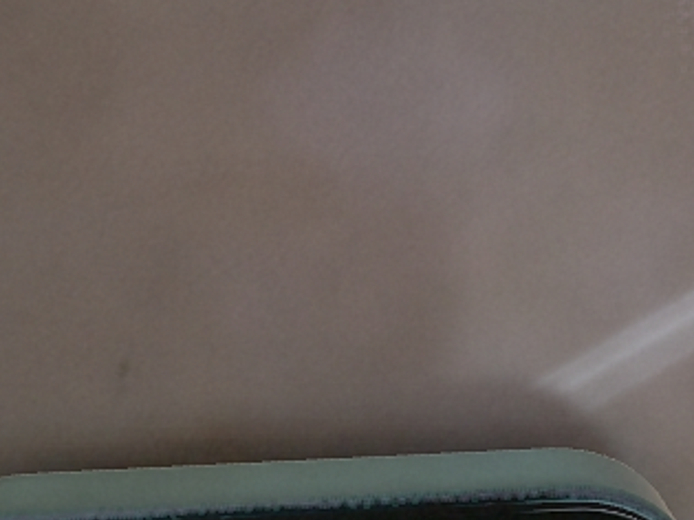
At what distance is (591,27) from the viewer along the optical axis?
0.091 metres

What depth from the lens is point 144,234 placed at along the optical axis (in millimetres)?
93

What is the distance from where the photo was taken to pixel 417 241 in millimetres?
95

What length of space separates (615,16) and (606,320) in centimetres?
2.7

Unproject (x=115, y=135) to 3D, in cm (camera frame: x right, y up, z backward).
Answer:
(-1.9, 1.0, -9.0)

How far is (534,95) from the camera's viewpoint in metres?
0.092

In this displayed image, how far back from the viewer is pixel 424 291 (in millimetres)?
97

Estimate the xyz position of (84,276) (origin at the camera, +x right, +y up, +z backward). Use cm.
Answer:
(-2.3, -0.1, -9.3)

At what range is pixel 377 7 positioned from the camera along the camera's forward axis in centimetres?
8.9

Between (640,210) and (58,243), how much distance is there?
51 mm

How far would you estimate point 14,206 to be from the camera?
3.57 inches

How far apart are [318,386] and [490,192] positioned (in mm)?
24

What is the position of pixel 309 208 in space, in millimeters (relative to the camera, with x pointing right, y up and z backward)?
(-3, 4, -93)

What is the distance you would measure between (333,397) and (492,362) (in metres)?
0.015

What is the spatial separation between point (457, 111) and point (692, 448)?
4.2cm

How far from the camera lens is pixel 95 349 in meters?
0.096

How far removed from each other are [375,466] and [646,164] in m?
0.036

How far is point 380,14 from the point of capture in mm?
89
